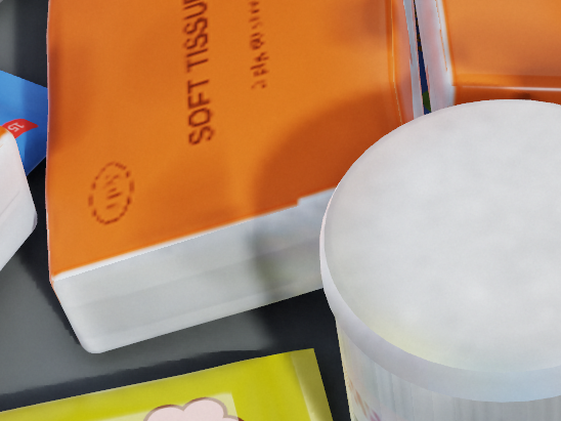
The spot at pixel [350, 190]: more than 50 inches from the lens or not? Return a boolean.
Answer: False
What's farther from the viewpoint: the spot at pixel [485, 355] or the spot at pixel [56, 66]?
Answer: spot at pixel [56, 66]
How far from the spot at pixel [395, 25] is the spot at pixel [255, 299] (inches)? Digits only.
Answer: 2.8
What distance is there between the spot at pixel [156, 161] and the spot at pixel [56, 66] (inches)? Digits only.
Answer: 2.0
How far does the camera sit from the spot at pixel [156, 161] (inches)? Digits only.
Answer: 24.0
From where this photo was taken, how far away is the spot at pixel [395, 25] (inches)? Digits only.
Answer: 24.2
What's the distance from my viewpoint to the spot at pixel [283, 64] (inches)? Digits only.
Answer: 24.2
